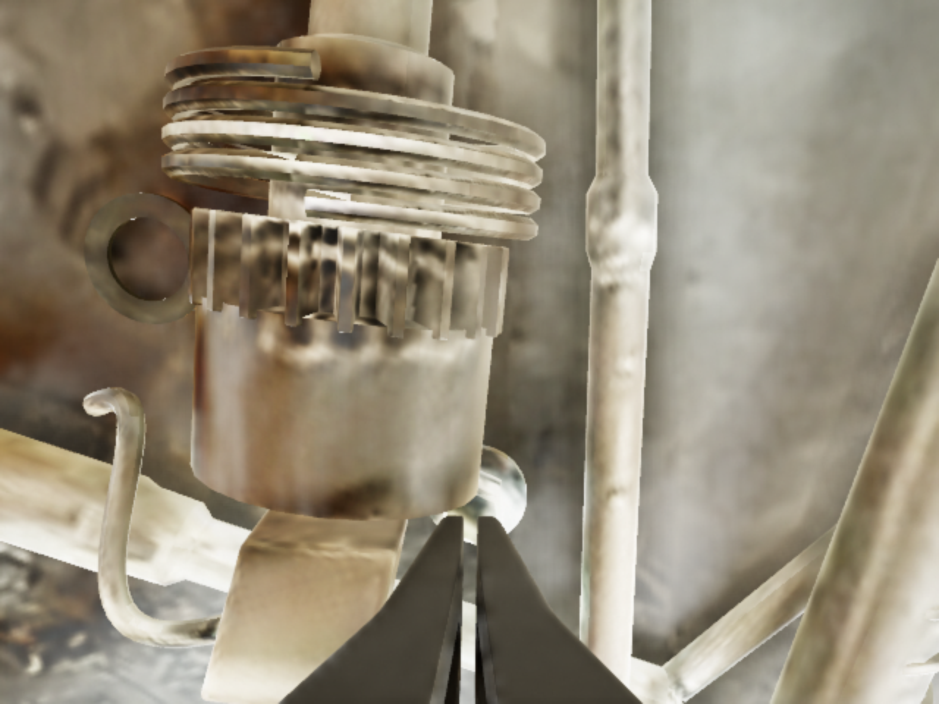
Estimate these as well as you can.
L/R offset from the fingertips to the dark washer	left 5.8 centimetres
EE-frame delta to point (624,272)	right 2.1 centimetres, up 4.4 centimetres and forward 0.7 centimetres
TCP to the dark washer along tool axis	2.7 centimetres
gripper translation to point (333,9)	left 1.6 centimetres, up 7.7 centimetres and forward 0.6 centimetres
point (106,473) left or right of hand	left
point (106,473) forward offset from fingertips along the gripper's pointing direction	1.1 centimetres
